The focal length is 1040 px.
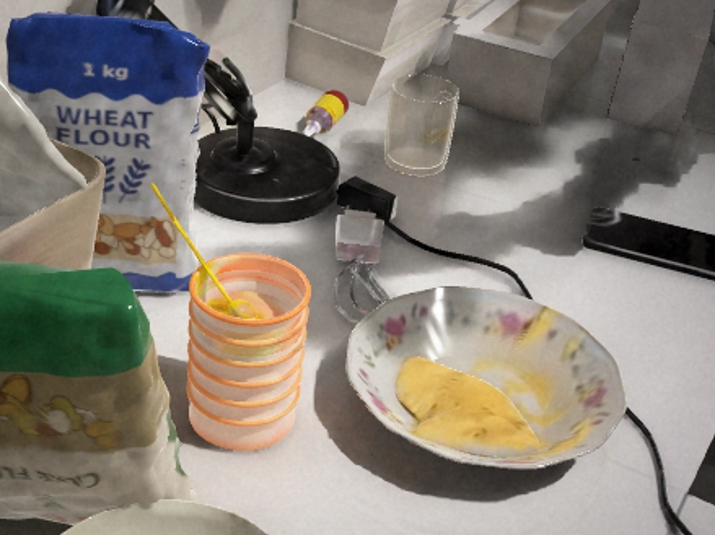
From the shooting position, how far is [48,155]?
0.653m

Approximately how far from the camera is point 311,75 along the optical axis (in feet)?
4.085

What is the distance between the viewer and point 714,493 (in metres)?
1.476

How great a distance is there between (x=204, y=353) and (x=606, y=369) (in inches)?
12.25

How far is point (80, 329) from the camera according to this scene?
0.496 m

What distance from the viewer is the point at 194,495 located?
0.654 meters

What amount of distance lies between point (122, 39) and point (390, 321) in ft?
0.968

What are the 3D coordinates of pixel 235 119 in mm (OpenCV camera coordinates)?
(-117, -142, 995)

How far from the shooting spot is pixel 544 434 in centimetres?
76.7

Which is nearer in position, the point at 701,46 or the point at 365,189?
the point at 365,189

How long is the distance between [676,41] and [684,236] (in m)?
0.275

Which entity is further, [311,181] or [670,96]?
[670,96]

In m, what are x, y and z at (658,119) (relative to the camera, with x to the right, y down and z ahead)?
(0.355, -0.175, 1.232)

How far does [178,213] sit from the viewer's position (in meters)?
0.829

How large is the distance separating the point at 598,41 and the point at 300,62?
1.342 ft

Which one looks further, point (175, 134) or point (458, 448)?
point (175, 134)

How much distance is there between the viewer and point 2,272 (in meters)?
0.502
